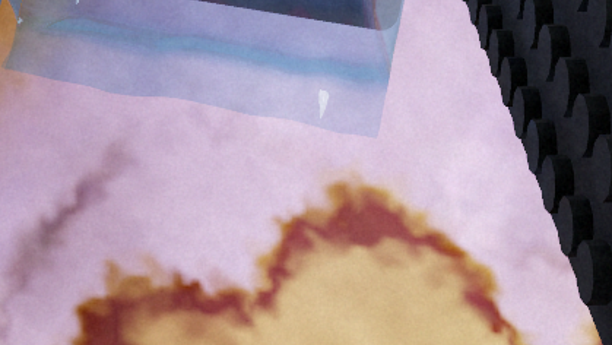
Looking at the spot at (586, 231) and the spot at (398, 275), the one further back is the spot at (398, 275).
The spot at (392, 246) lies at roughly 14.3 cm from the camera.
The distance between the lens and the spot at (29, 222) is 14.9 cm.
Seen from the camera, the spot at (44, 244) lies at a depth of 14.9 cm.
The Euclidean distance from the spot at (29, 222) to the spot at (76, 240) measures 0.6 cm.
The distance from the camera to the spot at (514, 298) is 14.1 cm.
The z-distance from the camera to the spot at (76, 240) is 14.8 cm.
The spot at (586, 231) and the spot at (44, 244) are 9.8 cm apart.
